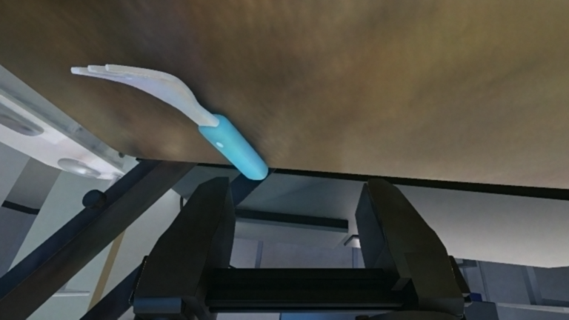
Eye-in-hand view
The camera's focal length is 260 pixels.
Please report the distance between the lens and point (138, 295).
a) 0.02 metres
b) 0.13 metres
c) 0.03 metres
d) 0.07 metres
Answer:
d) 0.07 metres
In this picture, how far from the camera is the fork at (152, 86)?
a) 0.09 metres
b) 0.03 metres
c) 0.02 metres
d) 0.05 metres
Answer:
a) 0.09 metres
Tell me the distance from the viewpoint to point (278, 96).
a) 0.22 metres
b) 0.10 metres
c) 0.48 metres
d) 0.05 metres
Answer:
b) 0.10 metres
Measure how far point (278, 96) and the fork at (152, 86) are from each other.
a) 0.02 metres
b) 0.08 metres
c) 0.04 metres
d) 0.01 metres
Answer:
c) 0.04 metres
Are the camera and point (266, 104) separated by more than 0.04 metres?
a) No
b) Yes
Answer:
b) Yes
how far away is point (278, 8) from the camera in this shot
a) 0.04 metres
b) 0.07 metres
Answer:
b) 0.07 metres
